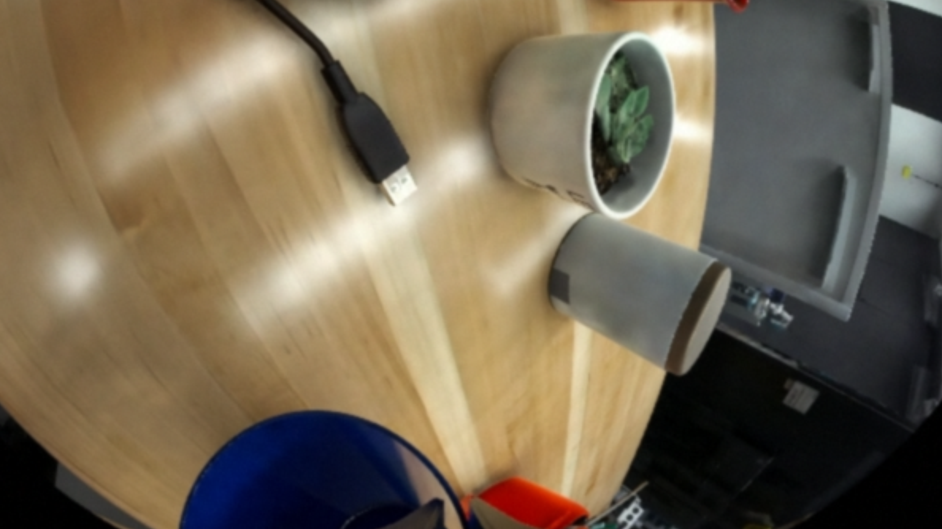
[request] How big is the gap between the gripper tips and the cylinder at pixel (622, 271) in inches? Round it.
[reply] around 6 in
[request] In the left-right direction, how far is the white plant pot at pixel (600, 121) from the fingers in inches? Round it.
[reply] 2 in right
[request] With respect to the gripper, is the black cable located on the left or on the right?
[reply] left
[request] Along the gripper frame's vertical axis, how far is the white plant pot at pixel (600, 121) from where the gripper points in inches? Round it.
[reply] 4 in up
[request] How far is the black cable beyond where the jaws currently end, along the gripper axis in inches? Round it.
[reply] around 2 in
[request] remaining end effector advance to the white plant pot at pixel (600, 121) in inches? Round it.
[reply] around 3 in
